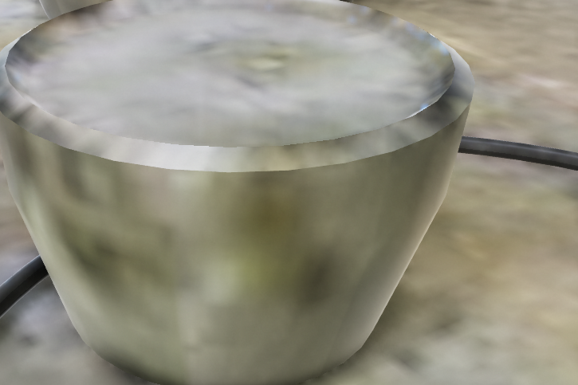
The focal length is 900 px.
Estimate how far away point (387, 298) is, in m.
0.23
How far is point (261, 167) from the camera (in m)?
0.18
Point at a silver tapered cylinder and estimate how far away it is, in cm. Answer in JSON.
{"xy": [316, 151], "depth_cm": 17.9}
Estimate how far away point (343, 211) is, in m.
0.19
